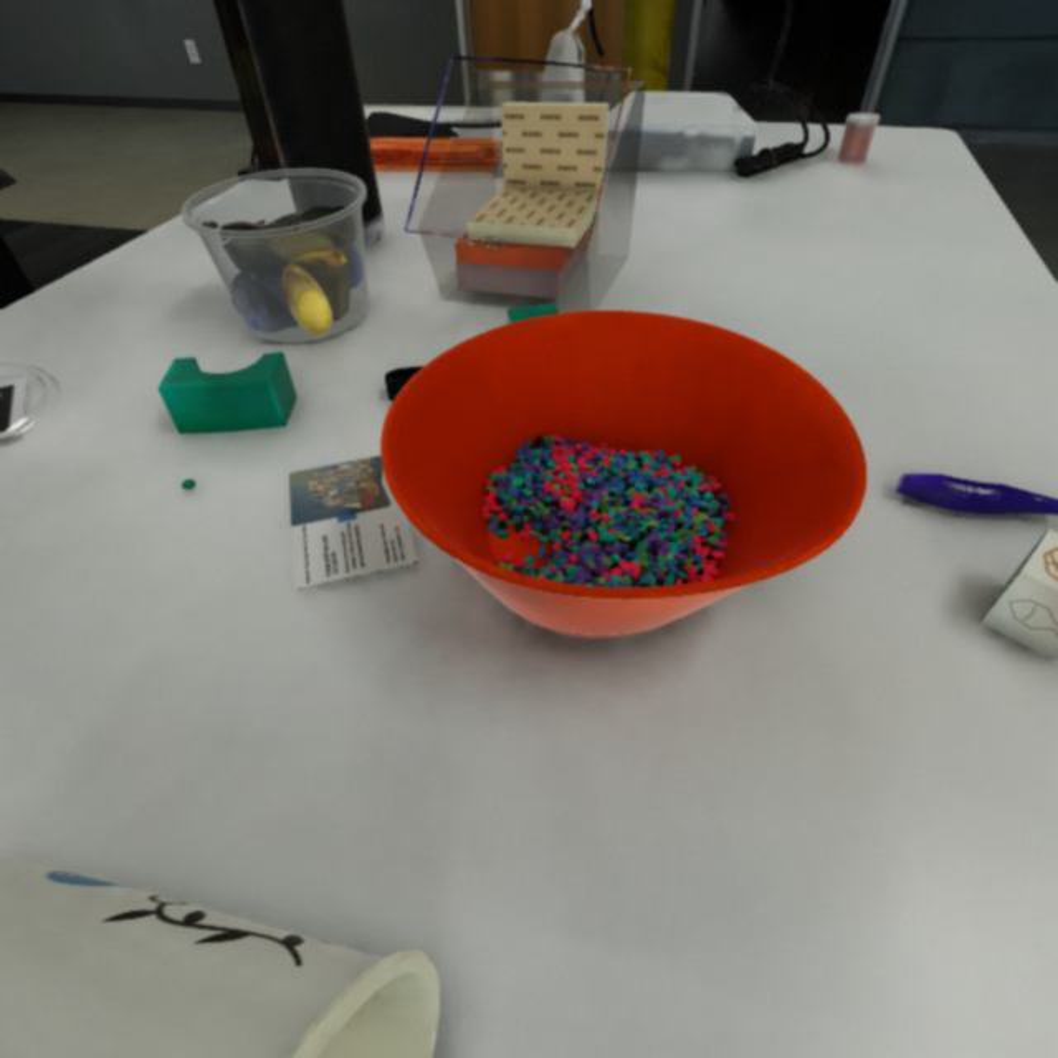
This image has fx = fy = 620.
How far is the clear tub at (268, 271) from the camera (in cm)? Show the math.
True size ≈ 9.3 cm
Edge pixels: (211, 256), (365, 254)
Apparent size = √((365 - 211)² + (256 - 254)²) = 154 px
Distance = focal length · true size / apparent size = 620 · 9.3 / 154 = 37.4 cm
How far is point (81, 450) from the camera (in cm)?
34.5
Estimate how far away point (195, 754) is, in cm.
21.9
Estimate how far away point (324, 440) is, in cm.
34.5
